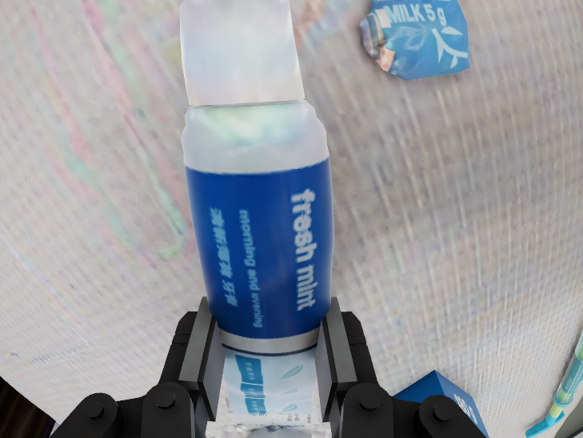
gap fingertips the small blue packet at (433, 48): 127 mm.
